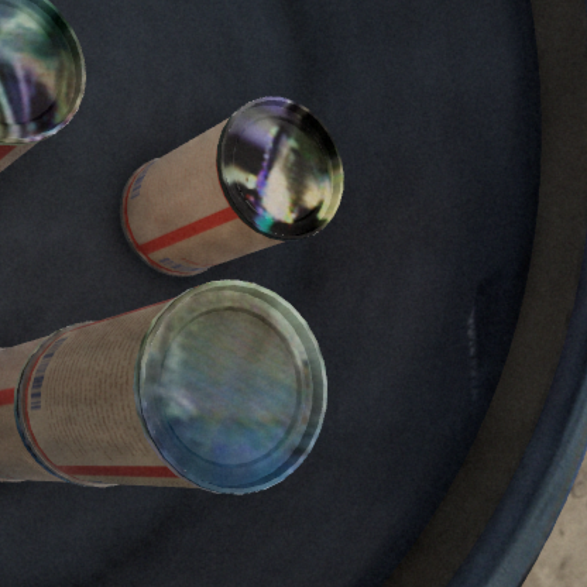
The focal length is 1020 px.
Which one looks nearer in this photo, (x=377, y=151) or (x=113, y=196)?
(x=113, y=196)

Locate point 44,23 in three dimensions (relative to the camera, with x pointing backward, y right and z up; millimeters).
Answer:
(-328, -77, 83)

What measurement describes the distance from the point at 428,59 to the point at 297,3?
8.0cm

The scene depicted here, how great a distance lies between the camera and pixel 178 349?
0.239m

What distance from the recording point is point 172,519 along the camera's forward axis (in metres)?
0.415

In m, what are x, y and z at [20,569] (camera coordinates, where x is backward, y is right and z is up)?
(-0.382, -0.103, -0.104)

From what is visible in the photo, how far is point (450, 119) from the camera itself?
0.424 m

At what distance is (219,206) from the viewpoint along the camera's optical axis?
362 millimetres

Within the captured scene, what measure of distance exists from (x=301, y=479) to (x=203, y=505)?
47 millimetres

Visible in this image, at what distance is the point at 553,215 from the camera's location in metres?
0.381

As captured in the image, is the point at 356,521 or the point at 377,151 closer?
the point at 356,521

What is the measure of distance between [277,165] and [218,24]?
0.405 feet

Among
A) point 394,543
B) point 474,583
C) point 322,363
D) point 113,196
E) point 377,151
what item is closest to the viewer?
point 322,363

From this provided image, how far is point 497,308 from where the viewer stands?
0.380 m

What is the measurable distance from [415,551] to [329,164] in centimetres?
14.3

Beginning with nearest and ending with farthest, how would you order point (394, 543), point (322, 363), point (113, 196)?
point (322, 363), point (394, 543), point (113, 196)

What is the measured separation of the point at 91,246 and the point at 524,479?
0.641ft

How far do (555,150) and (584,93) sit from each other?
23 millimetres

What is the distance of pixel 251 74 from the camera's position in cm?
46.9

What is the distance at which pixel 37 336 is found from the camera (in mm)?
399

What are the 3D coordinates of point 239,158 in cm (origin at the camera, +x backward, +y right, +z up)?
(-35.9, -1.9, 4.6)

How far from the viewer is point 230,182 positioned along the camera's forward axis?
0.356m
